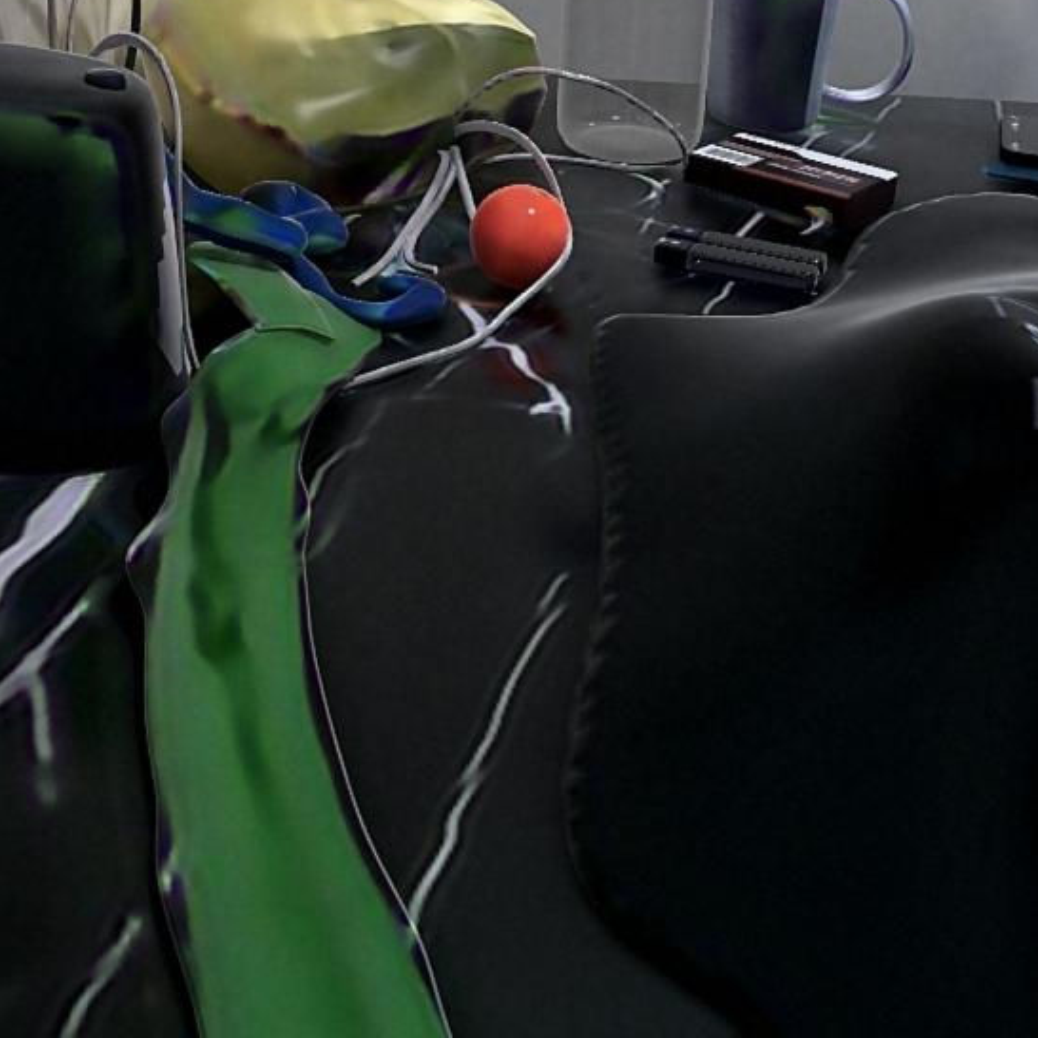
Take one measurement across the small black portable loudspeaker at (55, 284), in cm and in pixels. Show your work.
Physical size ≈ 14.7 cm
Edges: (25, 43), (78, 459)
Size in pixels = √((78 - 25)² + (459 - 43)²) = 419 px
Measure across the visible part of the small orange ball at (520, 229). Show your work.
Physical size ≈ 4.4 cm
Edges: (481, 269), (553, 197)
Size in pixels = √((553 - 481)² + (269 - 197)²) = 102 px
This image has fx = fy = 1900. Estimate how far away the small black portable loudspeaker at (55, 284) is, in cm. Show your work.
Distance = focal length · physical size / size in pixels = 1900 · 14.7 / 419 = 66.7 cm
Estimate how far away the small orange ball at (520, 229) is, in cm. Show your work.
Distance = focal length · physical size / size in pixels = 1900 · 4.4 / 102 = 82.0 cm
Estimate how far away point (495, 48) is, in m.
0.942
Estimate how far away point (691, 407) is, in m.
0.702
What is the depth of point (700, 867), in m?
0.490
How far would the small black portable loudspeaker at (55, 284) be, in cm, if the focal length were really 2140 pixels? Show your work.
Distance = focal length · physical size / size in pixels = 2140 · 14.7 / 419 = 75.1 cm
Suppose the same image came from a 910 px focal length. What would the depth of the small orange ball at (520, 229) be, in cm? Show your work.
Distance = focal length · physical size / size in pixels = 910 · 4.4 / 102 = 39.3 cm
